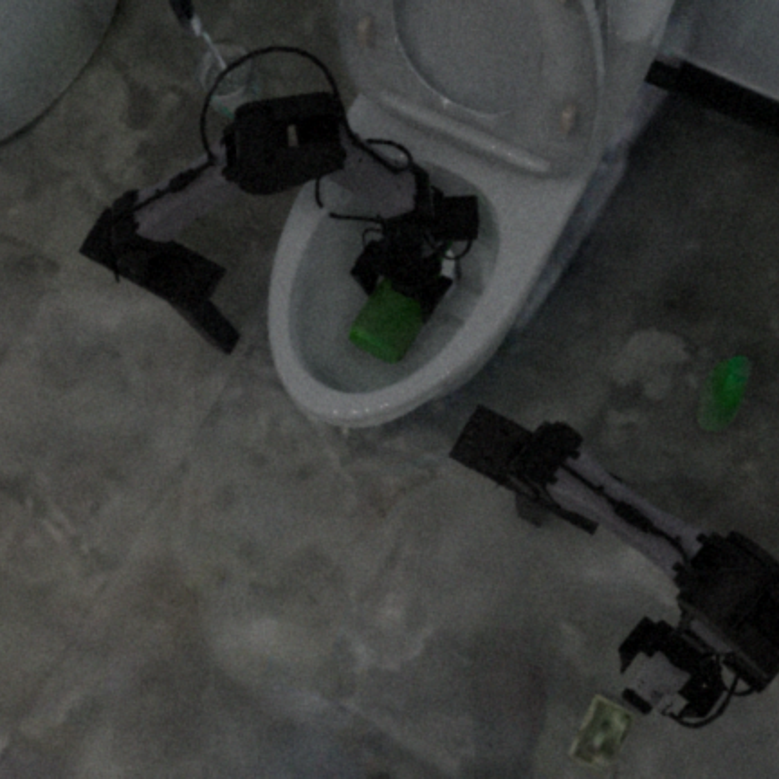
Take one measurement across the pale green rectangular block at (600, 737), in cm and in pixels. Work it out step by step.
Actual span ≈ 10.3 cm
Edge pixels: (586, 769), (616, 705)
Span in the image = √((616 - 586)² + (769 - 705)²) = 71 px
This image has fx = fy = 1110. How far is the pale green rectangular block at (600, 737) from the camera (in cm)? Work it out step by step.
Distance from the camera = focal length × actual span / span in the image = 1110 × 10.3 / 71 = 161.0 cm
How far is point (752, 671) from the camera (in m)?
1.367
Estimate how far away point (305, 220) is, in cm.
158.7
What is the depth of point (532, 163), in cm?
151.2
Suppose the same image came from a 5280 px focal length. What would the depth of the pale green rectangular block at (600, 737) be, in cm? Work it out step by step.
Distance from the camera = focal length × actual span / span in the image = 5280 × 10.3 / 71 = 766.0 cm
